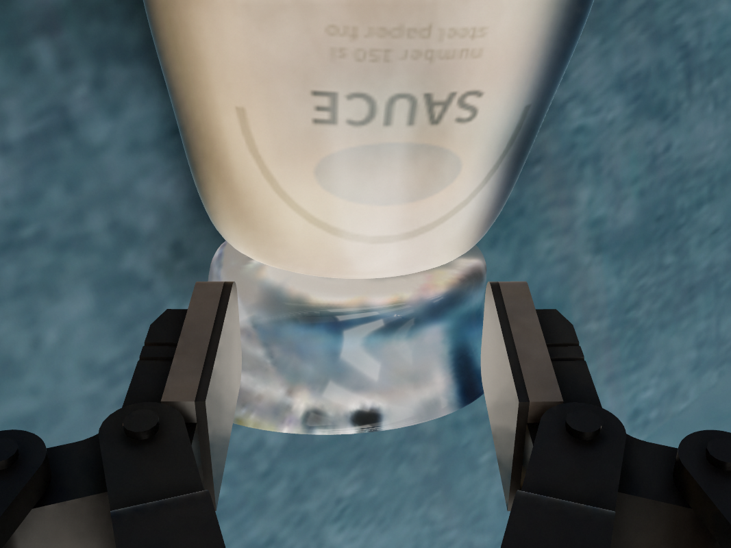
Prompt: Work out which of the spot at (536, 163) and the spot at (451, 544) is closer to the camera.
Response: spot at (536, 163)

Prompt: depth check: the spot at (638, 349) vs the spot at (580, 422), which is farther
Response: spot at (638, 349)

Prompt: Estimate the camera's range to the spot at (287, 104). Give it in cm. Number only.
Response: 18.5

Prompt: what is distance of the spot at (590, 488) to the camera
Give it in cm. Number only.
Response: 13.1

